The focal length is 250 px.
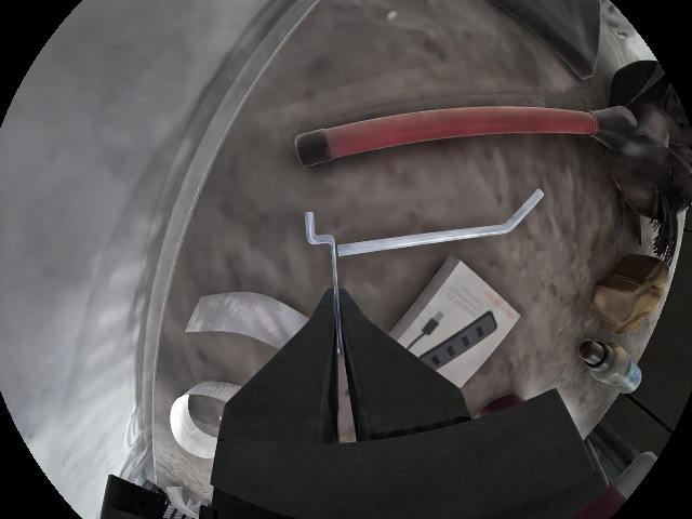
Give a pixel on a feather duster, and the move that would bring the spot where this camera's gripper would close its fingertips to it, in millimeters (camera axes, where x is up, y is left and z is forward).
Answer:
(315, 148), offset (69, 10, -6)

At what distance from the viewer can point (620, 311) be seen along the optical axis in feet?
0.347

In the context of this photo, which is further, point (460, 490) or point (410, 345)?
point (410, 345)

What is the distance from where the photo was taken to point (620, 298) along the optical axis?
0.352 ft

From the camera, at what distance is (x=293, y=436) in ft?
0.114

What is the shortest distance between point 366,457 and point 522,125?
0.502 ft

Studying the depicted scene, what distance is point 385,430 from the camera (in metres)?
0.035

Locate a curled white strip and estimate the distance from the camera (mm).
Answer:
(270,329), 120 mm

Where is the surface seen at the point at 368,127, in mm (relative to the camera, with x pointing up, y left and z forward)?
(61, -10, 106)

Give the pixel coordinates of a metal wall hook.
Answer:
(506, 227)

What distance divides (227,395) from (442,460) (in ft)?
0.492

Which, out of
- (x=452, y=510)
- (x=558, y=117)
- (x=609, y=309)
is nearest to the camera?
(x=452, y=510)

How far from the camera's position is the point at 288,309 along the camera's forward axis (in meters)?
0.132

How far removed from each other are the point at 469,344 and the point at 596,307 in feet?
0.437

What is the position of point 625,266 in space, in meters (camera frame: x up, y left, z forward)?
(-0.006, -0.238, 0.122)

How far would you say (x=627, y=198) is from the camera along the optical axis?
0.114 metres

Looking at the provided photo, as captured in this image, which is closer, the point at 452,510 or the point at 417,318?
the point at 452,510

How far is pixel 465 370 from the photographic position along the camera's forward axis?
0.432 ft

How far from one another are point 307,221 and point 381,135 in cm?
5.5

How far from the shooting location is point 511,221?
10.5cm
